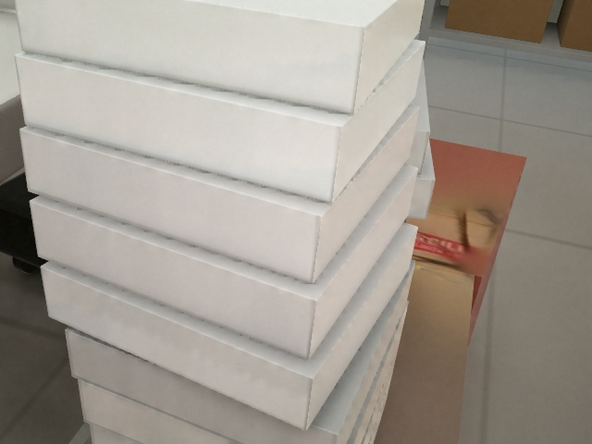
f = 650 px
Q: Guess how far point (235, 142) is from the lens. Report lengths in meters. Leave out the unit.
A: 0.333
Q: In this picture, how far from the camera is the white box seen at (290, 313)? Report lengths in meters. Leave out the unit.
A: 0.346
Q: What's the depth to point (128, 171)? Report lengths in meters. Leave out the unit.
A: 0.361
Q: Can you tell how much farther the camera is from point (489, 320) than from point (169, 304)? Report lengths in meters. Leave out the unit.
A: 1.083
